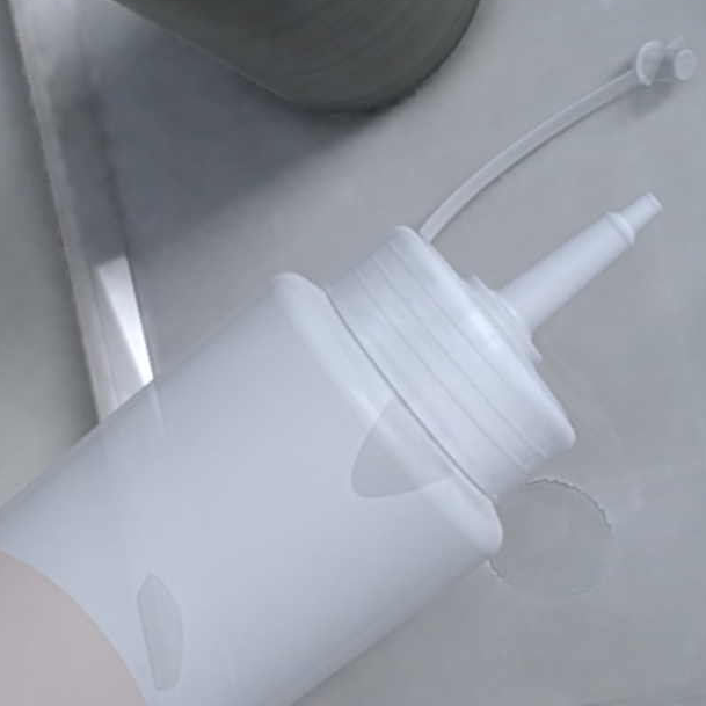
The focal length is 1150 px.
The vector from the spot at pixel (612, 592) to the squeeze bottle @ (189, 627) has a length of 9.2 centimeters.
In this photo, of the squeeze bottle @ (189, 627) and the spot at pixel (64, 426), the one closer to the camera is the squeeze bottle @ (189, 627).
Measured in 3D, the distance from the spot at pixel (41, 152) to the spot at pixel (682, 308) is 16.1 centimeters.
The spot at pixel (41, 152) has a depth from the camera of 29.6 centimeters.
